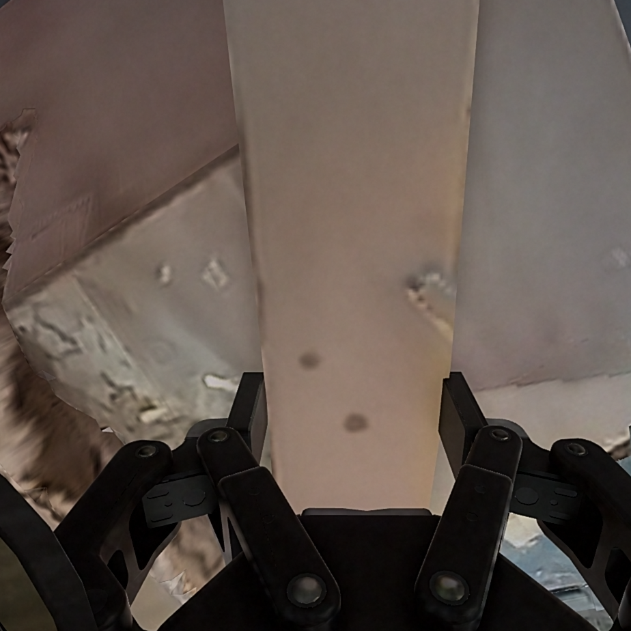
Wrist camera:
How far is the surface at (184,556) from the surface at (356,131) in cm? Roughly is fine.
Approx. 21cm.
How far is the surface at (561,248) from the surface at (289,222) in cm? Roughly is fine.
Approx. 9cm.
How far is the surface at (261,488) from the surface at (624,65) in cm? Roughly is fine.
Approx. 16cm.
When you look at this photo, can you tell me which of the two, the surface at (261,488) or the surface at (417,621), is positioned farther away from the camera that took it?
The surface at (261,488).
